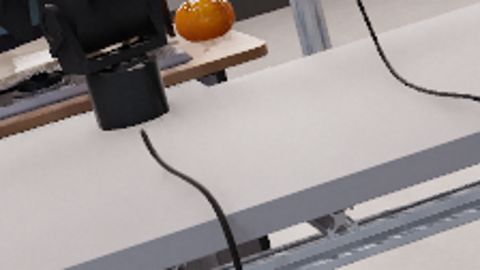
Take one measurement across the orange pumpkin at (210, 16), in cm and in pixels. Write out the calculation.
Real size: about 6.3 cm
Endpoints: (175, 25), (233, 11)
Apparent size = sqrt((233 - 175)^2 + (25 - 11)^2) = 60 px
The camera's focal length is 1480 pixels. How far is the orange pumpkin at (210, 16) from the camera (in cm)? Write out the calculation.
Depth = focal length * real size / apparent size = 1480 * 6.3 / 60 = 155.4 cm
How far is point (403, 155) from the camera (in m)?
0.902
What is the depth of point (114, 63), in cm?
117.8
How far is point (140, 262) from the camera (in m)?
0.867
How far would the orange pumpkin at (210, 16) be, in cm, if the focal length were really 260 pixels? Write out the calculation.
Depth = focal length * real size / apparent size = 260 * 6.3 / 60 = 27.3 cm
